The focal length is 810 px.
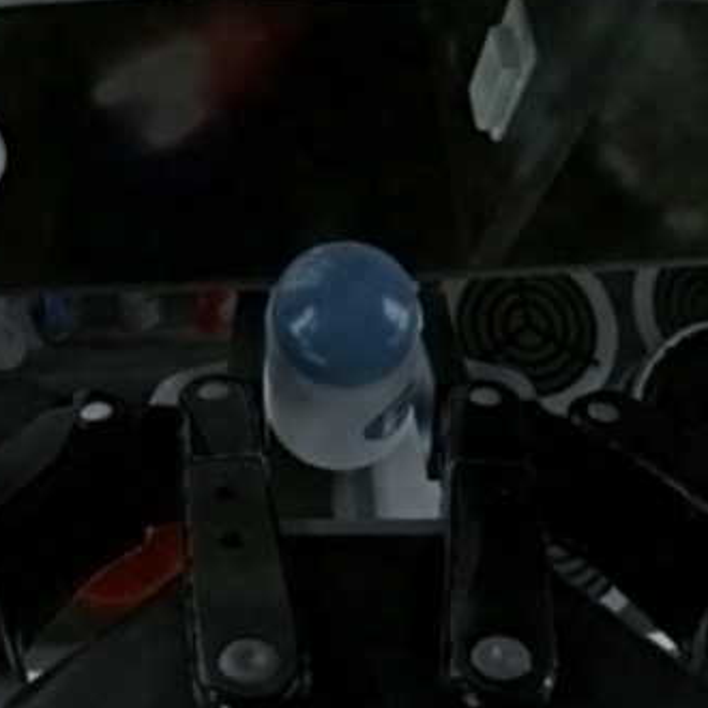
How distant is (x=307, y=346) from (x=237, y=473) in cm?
4.1

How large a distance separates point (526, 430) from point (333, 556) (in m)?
0.046

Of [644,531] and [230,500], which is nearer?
[230,500]

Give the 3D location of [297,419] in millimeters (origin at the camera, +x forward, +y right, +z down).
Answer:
(167, -12, 13)

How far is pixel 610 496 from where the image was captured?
0.436 feet

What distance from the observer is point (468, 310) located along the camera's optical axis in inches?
19.18

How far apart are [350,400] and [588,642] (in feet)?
0.239

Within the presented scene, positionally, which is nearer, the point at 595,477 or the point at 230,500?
the point at 230,500

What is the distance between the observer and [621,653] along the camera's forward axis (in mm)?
87

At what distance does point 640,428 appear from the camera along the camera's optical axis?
122mm

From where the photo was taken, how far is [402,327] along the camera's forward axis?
0.472ft

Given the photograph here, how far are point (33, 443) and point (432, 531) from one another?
0.059 metres

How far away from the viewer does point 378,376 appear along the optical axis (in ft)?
0.483

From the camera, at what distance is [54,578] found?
0.115 meters

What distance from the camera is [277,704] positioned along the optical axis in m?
0.075

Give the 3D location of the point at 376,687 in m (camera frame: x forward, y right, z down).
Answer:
(0.084, 0.003, 0.036)

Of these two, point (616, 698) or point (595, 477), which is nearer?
point (616, 698)
